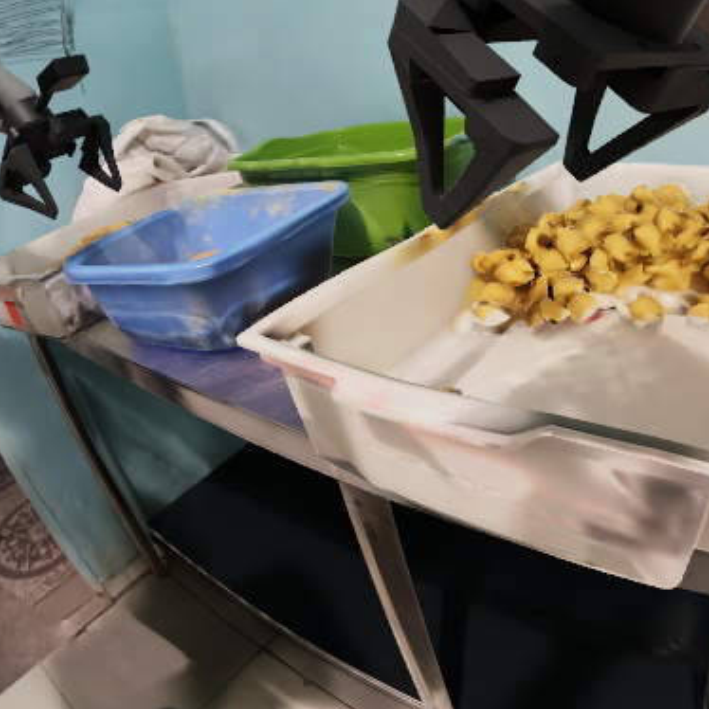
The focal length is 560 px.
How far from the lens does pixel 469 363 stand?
437 millimetres

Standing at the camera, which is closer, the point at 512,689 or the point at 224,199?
the point at 224,199

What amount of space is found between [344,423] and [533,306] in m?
0.241

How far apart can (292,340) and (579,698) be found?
788 millimetres

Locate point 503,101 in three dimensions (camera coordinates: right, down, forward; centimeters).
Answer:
(4.2, -7.5, 14.8)

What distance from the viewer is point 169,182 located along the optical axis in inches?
42.44

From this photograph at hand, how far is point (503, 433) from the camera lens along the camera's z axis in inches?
8.08

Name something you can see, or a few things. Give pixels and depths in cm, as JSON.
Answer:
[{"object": "blue tub", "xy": [241, 289], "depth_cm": 49.8}, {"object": "white tray", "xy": [679, 412], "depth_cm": 32.1}]

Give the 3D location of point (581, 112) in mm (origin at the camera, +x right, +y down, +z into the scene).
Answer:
(106, -116, 233)

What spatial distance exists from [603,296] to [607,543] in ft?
0.974

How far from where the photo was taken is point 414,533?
115.8 cm

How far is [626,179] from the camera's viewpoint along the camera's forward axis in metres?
0.566

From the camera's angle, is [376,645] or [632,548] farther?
[376,645]

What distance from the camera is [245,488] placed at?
1.409 m

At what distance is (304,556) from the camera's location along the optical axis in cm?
116.4

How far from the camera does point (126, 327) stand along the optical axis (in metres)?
0.587

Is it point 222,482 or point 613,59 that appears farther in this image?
point 222,482

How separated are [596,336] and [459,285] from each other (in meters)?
0.132
